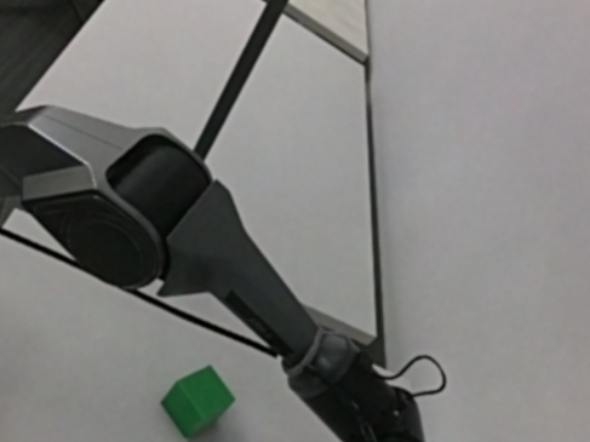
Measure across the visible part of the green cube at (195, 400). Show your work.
Real span ≈ 6.9 cm
Edge pixels: (170, 418), (222, 382)
Span in the image = √((222 − 170)² + (418 − 382)²) = 63 px
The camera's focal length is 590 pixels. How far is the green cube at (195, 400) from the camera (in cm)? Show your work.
Distance = focal length × real span ÷ span in the image = 590 × 6.9 ÷ 63 = 64.6 cm
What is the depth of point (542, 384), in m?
0.685
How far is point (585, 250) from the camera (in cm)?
71.1
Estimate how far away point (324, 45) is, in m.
1.575
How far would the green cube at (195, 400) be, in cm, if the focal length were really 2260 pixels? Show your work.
Distance = focal length × real span ÷ span in the image = 2260 × 6.9 ÷ 63 = 247.5 cm
